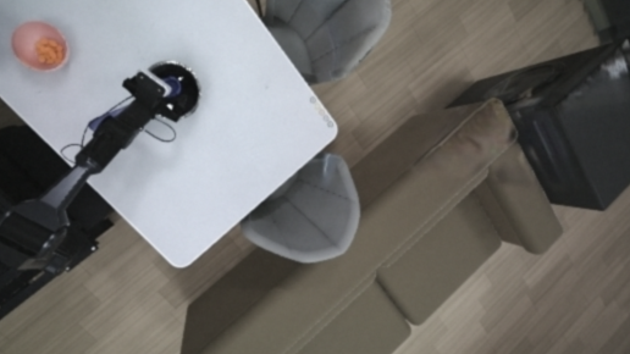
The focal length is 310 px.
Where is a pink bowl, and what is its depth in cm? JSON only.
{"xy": [21, 33], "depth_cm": 83.5}
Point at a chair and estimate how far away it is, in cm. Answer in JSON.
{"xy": [303, 12], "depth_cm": 124.2}
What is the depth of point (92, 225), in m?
1.462
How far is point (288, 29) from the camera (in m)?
1.336
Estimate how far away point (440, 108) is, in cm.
210.5
